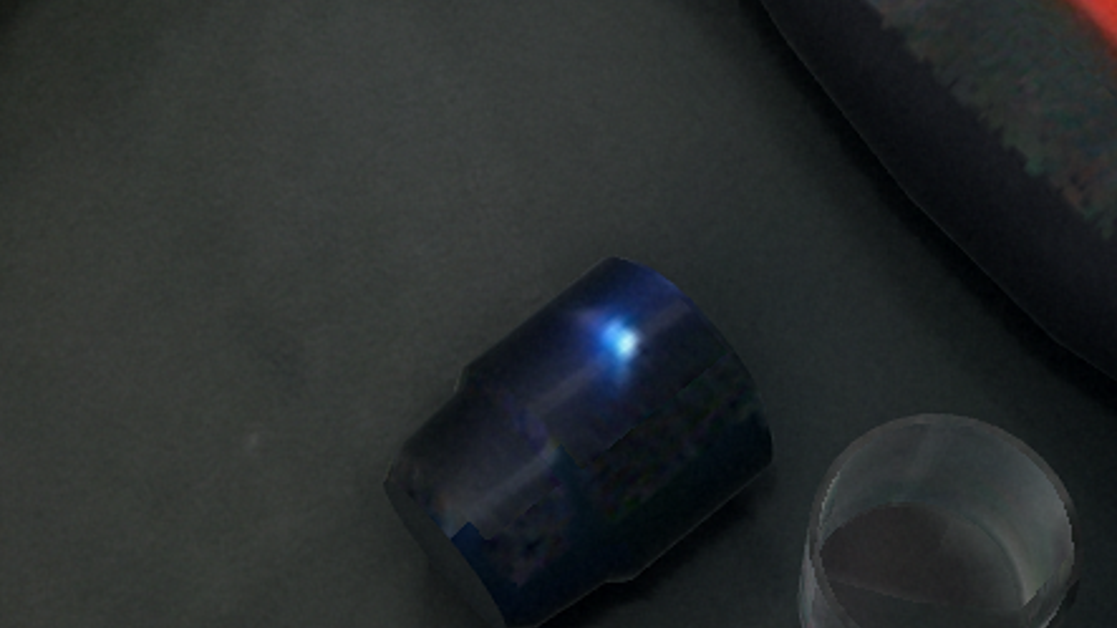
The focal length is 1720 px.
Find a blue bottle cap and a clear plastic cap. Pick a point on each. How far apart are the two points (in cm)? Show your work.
Blue bottle cap: at (661, 412), depth ≈ 13.8 cm
Clear plastic cap: at (936, 624), depth ≈ 15.2 cm
Offset in the image plane ≈ 3.1 cm
Depth offset = 15.2 - 13.8 = 1.4 cm
Straight-line distance = √(offset in the image plane² + depth offset²) = √(3.1² + 1.4²) = 3.4 cm
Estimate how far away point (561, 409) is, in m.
0.136
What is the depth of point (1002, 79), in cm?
14.8
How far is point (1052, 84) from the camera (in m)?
0.147
